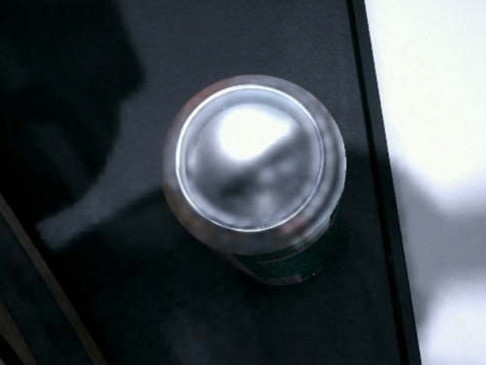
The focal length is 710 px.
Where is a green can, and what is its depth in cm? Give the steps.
Pixel: (268, 214)
Edge pixels: (159, 167), (343, 189)
Apparent span = √((343 - 159)² + (189 - 167)²) = 185 px
True span ≈ 5.1 cm
Depth = focal length × true span / apparent span = 710 × 5.1 / 185 = 19.6 cm
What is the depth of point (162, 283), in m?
0.318
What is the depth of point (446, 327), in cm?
31.6
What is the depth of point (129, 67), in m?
0.340
